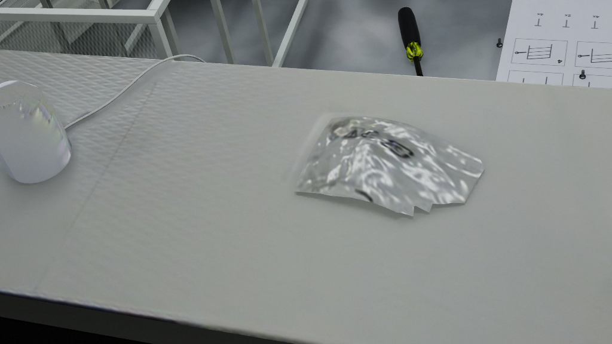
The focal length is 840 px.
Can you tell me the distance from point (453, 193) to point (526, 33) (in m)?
0.708

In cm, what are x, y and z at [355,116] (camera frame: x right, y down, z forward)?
(4.5, -5.0, 75.3)

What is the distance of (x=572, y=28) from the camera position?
1295mm

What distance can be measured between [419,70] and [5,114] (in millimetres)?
694

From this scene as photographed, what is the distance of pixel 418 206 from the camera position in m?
0.665

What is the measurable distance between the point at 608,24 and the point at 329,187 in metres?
0.783

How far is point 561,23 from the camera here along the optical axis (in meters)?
1.308

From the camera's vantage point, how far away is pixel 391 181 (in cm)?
68.2

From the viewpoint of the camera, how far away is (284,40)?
54.01 inches

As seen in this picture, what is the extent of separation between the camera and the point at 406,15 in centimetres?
134.1

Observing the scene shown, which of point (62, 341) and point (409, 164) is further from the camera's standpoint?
point (62, 341)

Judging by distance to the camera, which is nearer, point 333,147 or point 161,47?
point 333,147

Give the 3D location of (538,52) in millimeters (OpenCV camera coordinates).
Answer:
(353, -182, 1269)

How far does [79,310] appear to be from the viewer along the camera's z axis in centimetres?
67.3

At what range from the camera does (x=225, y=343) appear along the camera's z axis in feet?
2.113

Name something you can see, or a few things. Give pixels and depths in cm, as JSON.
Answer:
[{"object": "small clear hardware bag", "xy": [408, 172], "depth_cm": 68.9}]

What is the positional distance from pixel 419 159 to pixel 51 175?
335 millimetres

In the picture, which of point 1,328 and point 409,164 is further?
point 1,328
